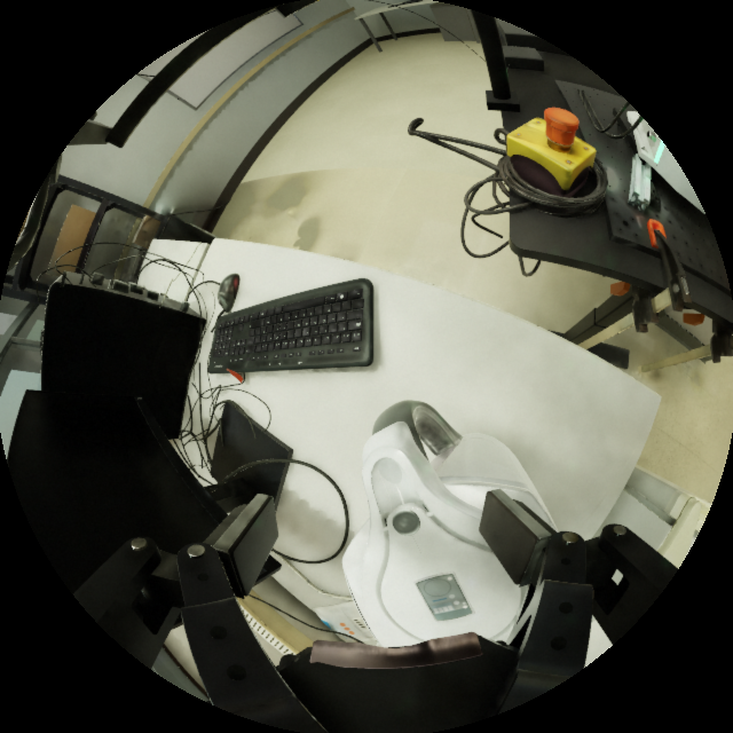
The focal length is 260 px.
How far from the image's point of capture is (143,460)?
292 millimetres

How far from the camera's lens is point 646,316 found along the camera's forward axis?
0.605 feet

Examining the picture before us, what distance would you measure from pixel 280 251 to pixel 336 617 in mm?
871

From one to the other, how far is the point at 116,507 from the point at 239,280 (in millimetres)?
591

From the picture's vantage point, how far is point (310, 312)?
1.478 ft

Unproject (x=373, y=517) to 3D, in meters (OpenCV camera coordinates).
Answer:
(0.004, 0.081, 0.122)

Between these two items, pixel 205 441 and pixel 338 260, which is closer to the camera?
pixel 338 260

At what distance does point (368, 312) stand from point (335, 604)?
0.618 metres

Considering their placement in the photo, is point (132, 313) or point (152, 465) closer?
point (152, 465)

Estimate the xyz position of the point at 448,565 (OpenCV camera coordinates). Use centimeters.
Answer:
(4.1, 9.9, 9.7)

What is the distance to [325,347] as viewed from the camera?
42.4 cm

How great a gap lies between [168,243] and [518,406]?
5.445ft

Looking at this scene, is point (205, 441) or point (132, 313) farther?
point (205, 441)

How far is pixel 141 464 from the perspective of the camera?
0.924 ft

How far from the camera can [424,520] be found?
0.356ft

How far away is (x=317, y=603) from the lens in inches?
16.16

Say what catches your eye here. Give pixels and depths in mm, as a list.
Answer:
- black keyboard (286, 323): 474 mm
- yellow emergency stop box (549, 160): 163 mm
- computer mouse (229, 288): 576 mm

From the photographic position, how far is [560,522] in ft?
0.831
